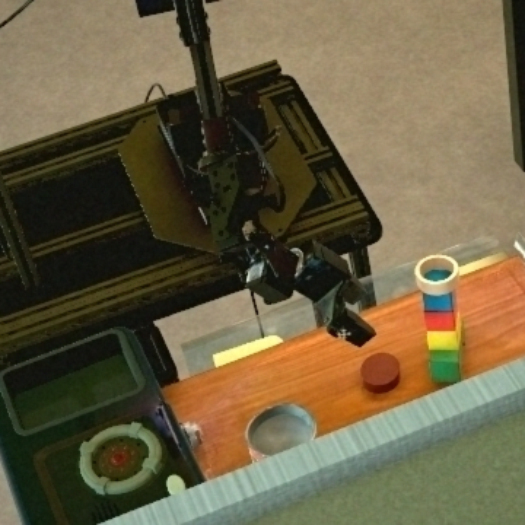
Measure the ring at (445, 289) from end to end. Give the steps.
Actual size ≈ 4.2 cm
Opposite edges: (415, 275), (459, 275)
Apparent size = 459 - 415 = 44 px
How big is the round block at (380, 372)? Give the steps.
Actual size ≈ 4.4 cm
Opposite edges: (380, 352), (380, 393)
Apparent size = 393 - 352 = 41 px
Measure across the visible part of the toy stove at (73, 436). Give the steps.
Actual size ≈ 17.8 cm
Opposite edges: (0, 463), (167, 403)
Apparent size = √((167 - 0)² + (463 - 403)²) = 177 px
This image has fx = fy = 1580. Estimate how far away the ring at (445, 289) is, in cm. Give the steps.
Depth = focal length × actual size / apparent size = 1580 × 4.2 / 44 = 150.8 cm
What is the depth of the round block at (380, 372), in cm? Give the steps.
Depth = focal length × actual size / apparent size = 1580 × 4.4 / 41 = 169.6 cm
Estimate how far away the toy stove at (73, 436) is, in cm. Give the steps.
Depth = focal length × actual size / apparent size = 1580 × 17.8 / 177 = 158.9 cm
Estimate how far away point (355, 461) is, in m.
1.18
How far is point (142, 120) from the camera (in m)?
1.97
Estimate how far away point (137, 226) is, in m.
1.88
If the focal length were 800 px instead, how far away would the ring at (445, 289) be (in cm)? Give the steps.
Depth = focal length × actual size / apparent size = 800 × 4.2 / 44 = 76.4 cm
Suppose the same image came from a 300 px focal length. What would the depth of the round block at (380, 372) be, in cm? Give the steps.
Depth = focal length × actual size / apparent size = 300 × 4.4 / 41 = 32.2 cm
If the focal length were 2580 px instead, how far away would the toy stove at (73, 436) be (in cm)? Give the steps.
Depth = focal length × actual size / apparent size = 2580 × 17.8 / 177 = 259.5 cm
